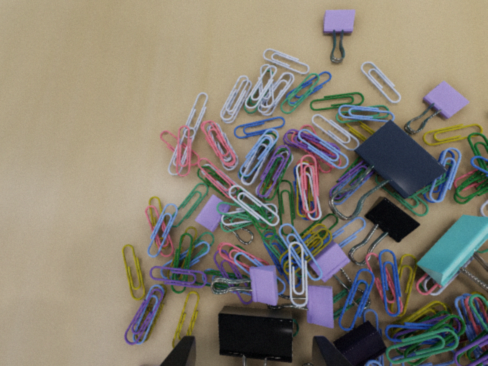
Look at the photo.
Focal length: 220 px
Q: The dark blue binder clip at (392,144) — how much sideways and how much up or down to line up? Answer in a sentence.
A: Correction is 6.4 cm right and 7.5 cm up.
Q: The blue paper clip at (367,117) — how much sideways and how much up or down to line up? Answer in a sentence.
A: Correction is 6.0 cm right and 8.8 cm up.
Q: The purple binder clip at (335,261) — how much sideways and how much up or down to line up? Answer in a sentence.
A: Correction is 3.9 cm right and 2.1 cm up.
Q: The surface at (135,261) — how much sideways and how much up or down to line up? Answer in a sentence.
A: Correction is 6.0 cm left and 1.5 cm up.
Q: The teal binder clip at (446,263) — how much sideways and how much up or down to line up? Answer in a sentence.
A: Correction is 7.8 cm right and 2.8 cm up.
